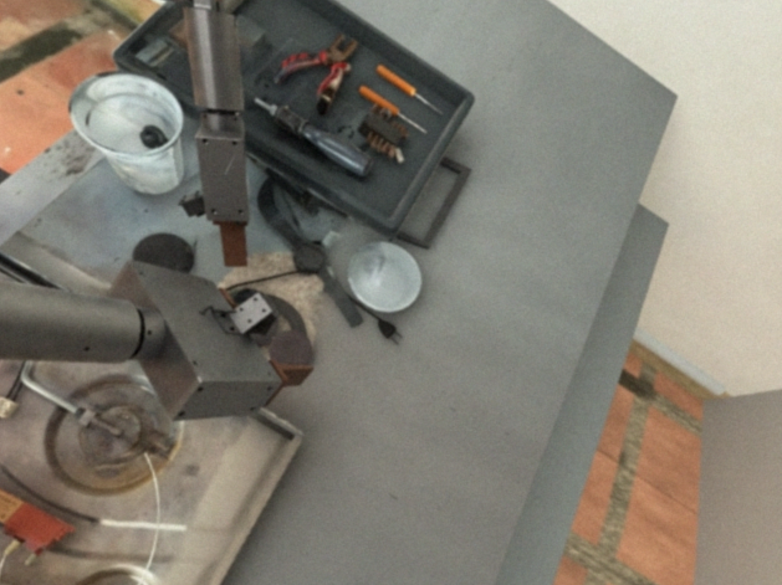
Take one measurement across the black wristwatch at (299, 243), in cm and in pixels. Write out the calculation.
Actual span ≈ 25.4 cm
Edges: (261, 185), (354, 326)
Span in pixels = √((354 - 261)² + (326 - 185)²) = 169 px
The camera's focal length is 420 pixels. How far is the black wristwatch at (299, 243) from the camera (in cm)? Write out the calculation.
Distance from the camera = focal length × actual span / span in pixels = 420 × 25.4 / 169 = 63.1 cm
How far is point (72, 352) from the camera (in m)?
0.275
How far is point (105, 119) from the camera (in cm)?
53.5
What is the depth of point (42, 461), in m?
0.454
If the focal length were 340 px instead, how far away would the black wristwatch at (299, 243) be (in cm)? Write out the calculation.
Distance from the camera = focal length × actual span / span in pixels = 340 × 25.4 / 169 = 51.1 cm
